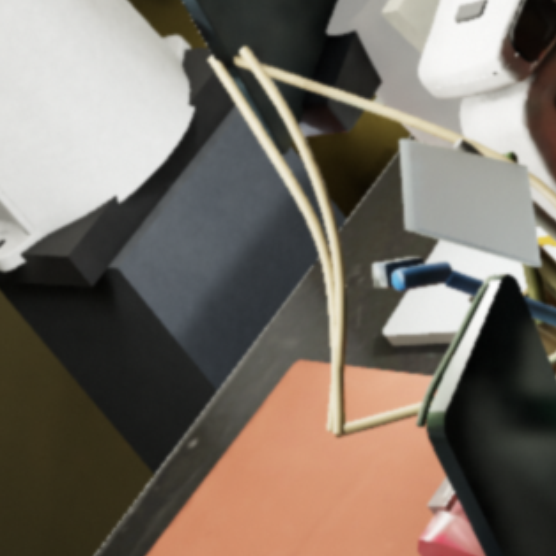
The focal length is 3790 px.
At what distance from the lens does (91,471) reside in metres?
3.079

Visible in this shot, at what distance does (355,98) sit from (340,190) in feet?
2.599

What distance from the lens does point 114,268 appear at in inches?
85.19

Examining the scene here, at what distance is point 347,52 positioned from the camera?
5.773 feet

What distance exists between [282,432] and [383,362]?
0.063 m

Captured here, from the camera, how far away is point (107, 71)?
216.5 centimetres

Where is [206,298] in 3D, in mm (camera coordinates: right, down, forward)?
(-42, 12, 2203)

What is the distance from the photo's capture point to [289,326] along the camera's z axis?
78.79 inches

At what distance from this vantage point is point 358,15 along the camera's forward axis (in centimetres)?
176.4

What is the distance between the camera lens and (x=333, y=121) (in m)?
1.751

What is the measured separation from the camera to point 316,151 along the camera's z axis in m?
2.445

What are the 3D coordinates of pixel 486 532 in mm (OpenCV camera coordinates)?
(81, 99, 1469)
